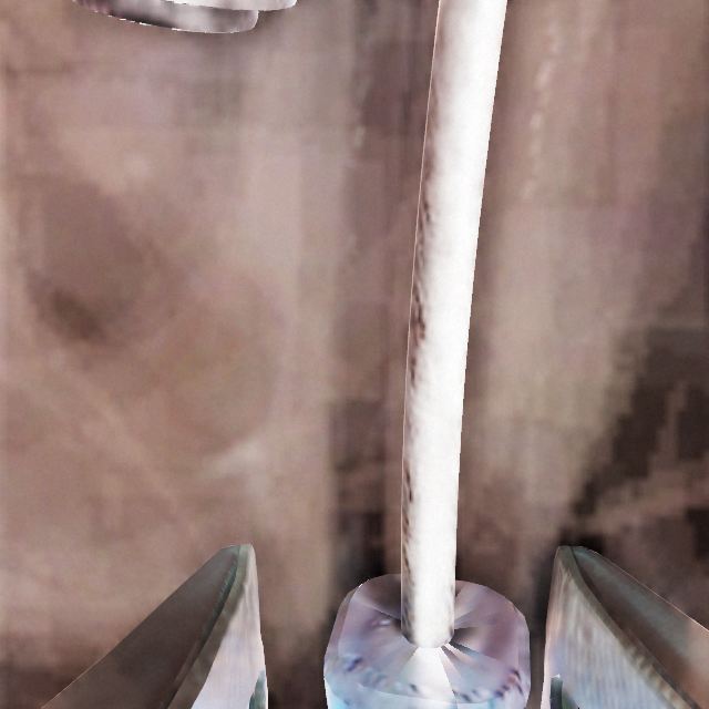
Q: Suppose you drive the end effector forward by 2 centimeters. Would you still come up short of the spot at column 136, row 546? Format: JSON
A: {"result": false}
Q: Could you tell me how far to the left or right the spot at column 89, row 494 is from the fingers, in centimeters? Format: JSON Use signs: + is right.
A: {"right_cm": -3.3}
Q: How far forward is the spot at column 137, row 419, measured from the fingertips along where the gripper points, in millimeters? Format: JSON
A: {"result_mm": 10}
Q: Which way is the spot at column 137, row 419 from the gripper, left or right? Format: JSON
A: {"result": "left"}
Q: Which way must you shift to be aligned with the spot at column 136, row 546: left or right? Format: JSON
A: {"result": "left"}
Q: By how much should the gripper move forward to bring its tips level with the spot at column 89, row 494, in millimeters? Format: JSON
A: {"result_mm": 11}
